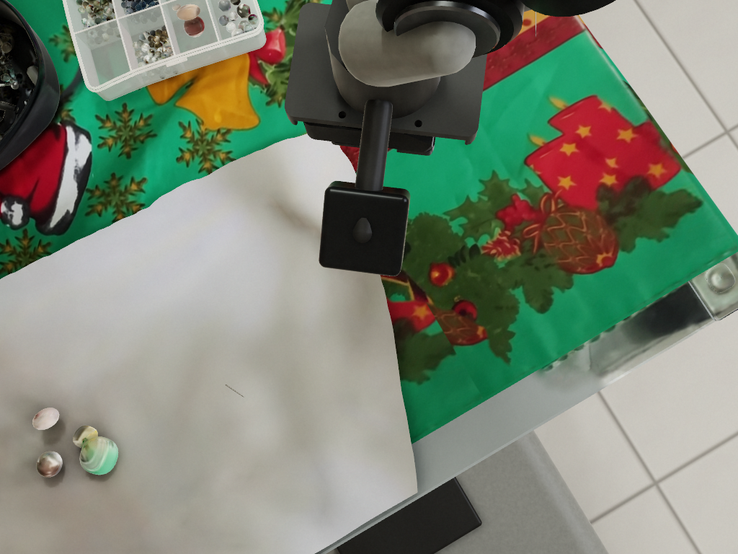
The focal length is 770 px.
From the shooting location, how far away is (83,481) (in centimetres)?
52.8

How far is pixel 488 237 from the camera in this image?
1.821 ft

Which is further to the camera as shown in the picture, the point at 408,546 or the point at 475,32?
the point at 408,546

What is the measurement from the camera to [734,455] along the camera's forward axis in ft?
4.272

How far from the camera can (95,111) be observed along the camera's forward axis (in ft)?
1.906

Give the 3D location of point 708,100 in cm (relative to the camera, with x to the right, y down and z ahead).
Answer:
(61.8, -32.1, 140.0)

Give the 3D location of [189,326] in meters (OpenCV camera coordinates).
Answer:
(-0.127, 0.035, 0.547)

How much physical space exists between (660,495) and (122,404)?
3.432ft

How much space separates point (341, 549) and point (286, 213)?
69.8cm

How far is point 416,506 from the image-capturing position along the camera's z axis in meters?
1.107

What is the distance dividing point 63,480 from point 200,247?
18.6 centimetres

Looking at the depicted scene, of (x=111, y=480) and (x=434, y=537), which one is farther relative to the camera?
(x=434, y=537)

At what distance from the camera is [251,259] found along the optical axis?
1.820 feet

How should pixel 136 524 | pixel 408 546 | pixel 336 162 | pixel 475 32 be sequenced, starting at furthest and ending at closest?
1. pixel 408 546
2. pixel 336 162
3. pixel 136 524
4. pixel 475 32

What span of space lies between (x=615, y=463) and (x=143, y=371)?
0.992m

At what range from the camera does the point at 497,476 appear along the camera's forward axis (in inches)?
43.90

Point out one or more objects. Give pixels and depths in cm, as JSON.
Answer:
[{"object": "glossy brown bead", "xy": [49, 462], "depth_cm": 51.9}, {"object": "pink oval bead", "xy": [39, 423], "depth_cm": 52.1}]

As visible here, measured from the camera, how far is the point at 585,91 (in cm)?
56.9
